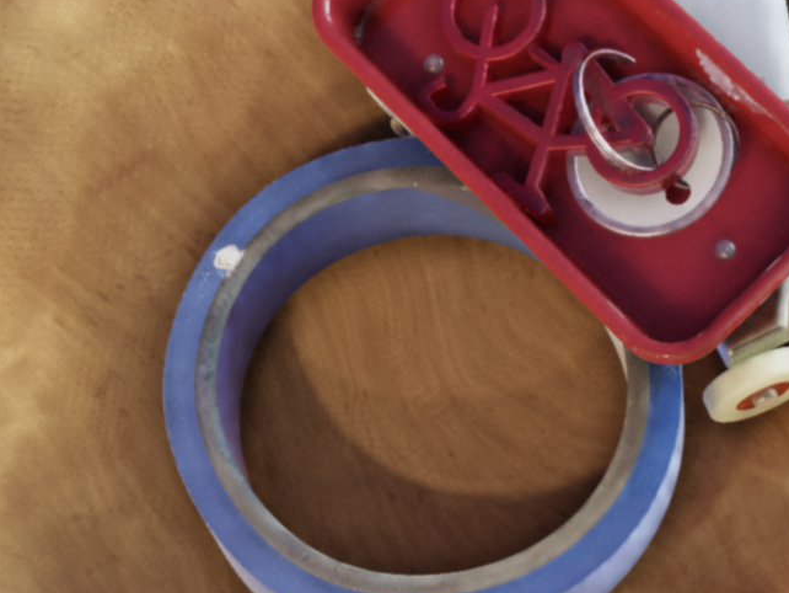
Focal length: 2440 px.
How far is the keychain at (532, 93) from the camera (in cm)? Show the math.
True size ≈ 5.3 cm
Opposite edges: (440, 18), (653, 193)
Size in the image = √((653 - 440)² + (193 - 18)²) = 276 px
Distance = focal length × true size / size in the image = 2440 × 5.3 / 276 = 46.9 cm
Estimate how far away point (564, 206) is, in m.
0.443
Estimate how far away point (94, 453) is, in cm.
45.6
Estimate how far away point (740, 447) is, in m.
0.451
